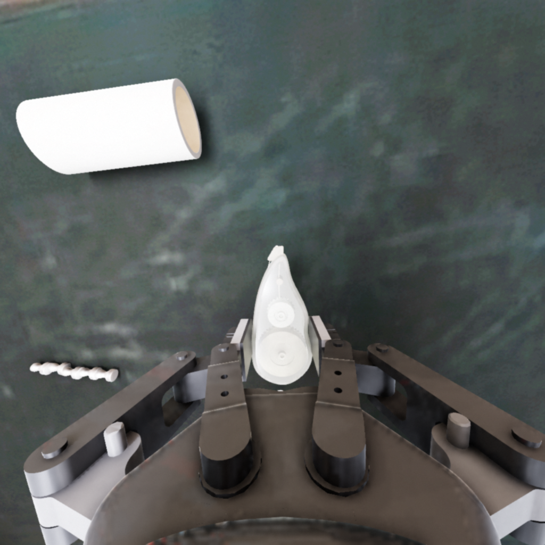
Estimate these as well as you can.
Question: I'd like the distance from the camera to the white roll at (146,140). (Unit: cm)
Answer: 14.4cm

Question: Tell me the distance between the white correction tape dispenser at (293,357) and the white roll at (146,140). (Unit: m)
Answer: 0.167m

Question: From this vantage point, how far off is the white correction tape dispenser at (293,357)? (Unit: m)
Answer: 0.149m

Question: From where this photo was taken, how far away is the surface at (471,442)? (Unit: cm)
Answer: 6.3cm

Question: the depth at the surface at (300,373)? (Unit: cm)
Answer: 15.1cm

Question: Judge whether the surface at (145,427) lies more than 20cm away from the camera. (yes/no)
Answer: no

